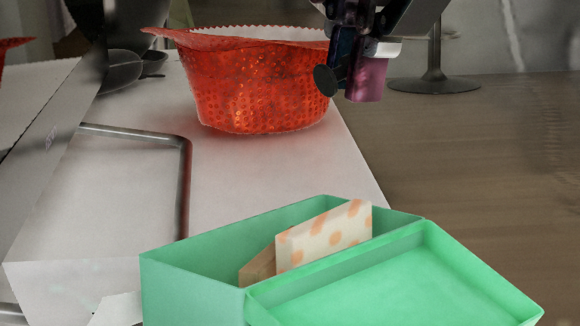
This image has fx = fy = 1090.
**Question:** Tell me the distance from the viewpoint to the red hat @ column 273, row 93. Use cm.
**Answer:** 106.7 cm

**Question:** At what distance from the camera does the spot at column 72, row 280 appear? Use cm.
**Answer:** 62.3 cm

**Question:** 60 cm — is the spot at column 175, row 197 closer than that to the camera? True or false?
**Answer:** false

**Question:** Find the depth of the black knob @ column 322, row 76. Use cm.
**Answer:** 60.2 cm

**Question:** Please report the distance between the lens and the spot at column 10, row 121. Use cm.
**Answer:** 66.6 cm

